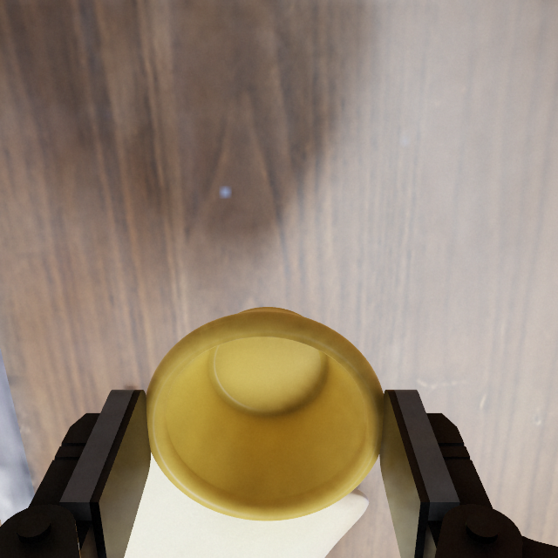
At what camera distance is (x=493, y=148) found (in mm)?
199

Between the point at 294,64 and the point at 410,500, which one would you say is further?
the point at 294,64

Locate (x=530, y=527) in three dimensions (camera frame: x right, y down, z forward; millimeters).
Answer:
(110, 109, 270)

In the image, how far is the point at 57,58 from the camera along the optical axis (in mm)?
187

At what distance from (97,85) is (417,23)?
99 millimetres

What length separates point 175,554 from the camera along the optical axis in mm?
252

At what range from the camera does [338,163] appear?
0.200 m

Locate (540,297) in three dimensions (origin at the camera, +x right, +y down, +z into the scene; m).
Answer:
(0.094, 0.007, 0.222)

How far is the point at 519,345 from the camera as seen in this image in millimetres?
230

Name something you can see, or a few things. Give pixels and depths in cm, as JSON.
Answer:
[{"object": "small yellow stacking cup", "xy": [226, 385], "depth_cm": 17.0}]

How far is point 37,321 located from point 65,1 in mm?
110

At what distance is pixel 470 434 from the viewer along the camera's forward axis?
248 mm

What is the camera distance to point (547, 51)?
0.610 ft

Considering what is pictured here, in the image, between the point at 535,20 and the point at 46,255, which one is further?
the point at 46,255

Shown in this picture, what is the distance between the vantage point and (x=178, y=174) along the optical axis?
0.663 ft

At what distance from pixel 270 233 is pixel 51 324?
88 millimetres

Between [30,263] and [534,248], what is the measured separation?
176 mm

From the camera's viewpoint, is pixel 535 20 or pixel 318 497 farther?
pixel 535 20
